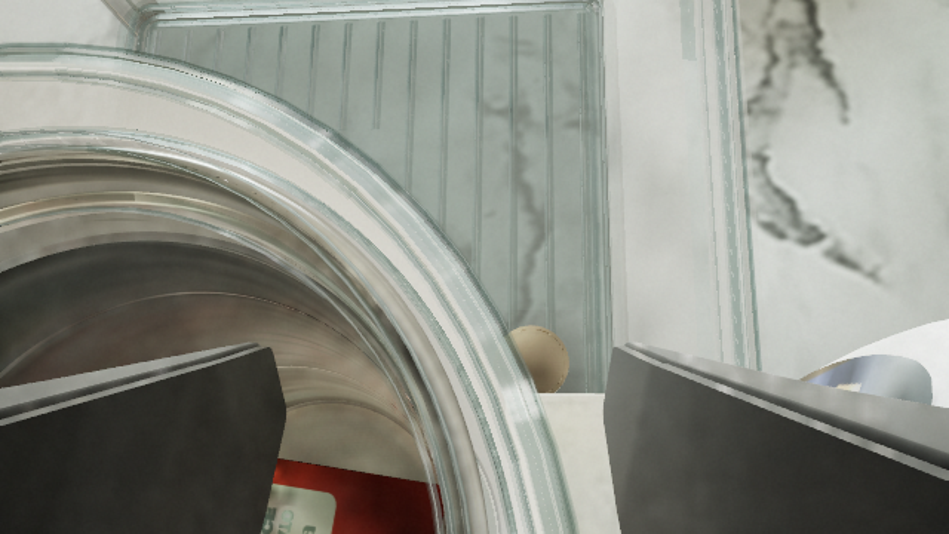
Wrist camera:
Along the tool's pointing axis, how far past the tip is the surface at (599, 488) (inches)? A rough figure will do. Tell me briefly.
Approx. 2 in.

Tell me the along-axis distance from the gripper's tips to the surface at (838, 384). Answer in inches. A rough figure will do. Tell me briefly.
1 in more.

how far is the surface at (899, 20) in front of gripper along the direction its pointing
Answer in inches. A rough figure will do. Tell me briefly.
About 6 in along the axis.

